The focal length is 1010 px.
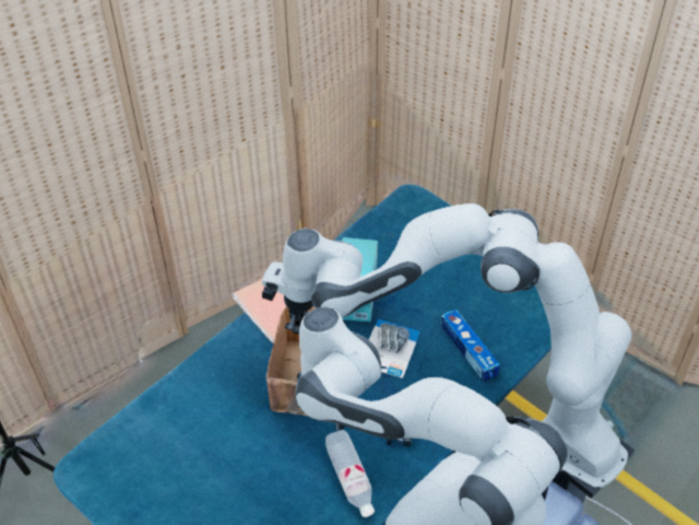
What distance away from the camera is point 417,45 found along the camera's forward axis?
10.979ft

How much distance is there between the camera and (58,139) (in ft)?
8.965

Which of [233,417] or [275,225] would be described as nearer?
[233,417]

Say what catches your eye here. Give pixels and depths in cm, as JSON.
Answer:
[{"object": "clear plastic bottle", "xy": [346, 461], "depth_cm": 240.0}, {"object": "correction tape pack", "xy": [394, 357], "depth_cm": 266.8}, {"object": "blue cookie box", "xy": [468, 337], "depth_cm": 265.7}]

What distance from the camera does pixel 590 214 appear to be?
3225mm

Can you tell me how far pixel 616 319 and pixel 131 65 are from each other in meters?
1.439

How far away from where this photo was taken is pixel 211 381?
8.621 feet

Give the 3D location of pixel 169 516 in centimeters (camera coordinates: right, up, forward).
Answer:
(-42.1, -59.5, 237.6)

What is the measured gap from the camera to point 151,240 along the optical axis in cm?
319.5

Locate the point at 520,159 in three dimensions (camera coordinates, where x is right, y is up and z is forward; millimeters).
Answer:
(574, 346, 3370)

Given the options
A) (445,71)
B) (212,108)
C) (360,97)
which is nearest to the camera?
(212,108)

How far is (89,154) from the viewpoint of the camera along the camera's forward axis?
282.8cm

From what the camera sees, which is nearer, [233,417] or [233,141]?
[233,417]

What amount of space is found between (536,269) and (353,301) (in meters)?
0.403

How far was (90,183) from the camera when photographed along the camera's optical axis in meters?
2.896

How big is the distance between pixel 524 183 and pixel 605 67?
649 mm

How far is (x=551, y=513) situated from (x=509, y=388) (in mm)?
375

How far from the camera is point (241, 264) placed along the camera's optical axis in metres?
3.549
